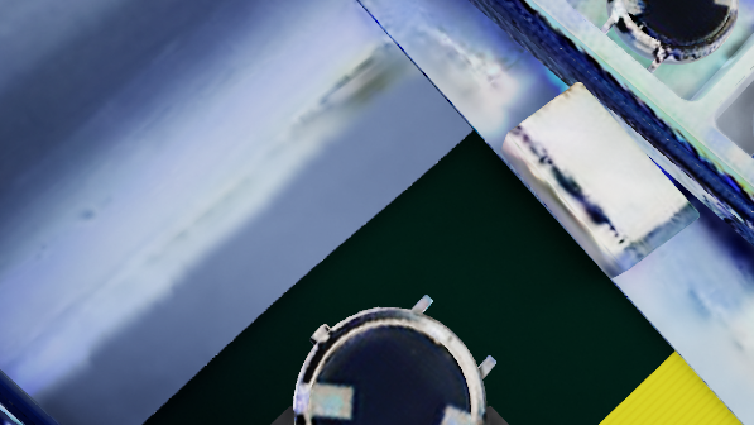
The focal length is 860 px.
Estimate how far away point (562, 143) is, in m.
0.285
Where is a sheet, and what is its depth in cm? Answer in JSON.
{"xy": [166, 52], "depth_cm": 32.2}
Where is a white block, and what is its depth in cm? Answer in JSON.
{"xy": [576, 147], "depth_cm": 28.4}
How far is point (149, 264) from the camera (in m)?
0.296
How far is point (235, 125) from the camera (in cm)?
31.2
